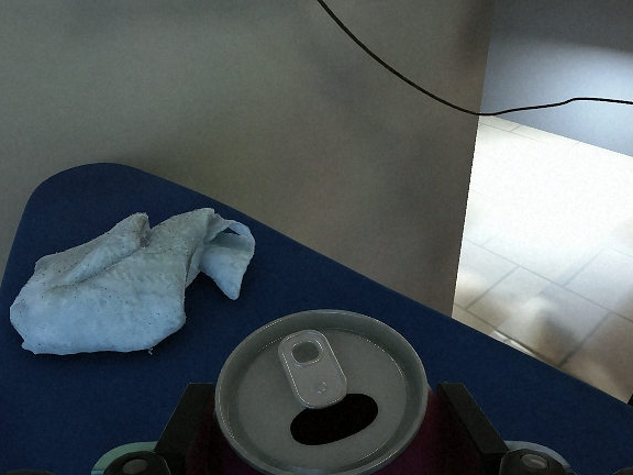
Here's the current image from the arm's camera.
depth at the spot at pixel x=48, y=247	15.4 inches
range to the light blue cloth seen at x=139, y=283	11.2 inches
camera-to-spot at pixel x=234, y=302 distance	13.4 inches
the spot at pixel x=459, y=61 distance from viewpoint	33.8 inches
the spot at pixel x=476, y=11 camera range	32.8 inches
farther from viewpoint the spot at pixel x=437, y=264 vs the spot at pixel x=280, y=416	the spot at pixel x=437, y=264
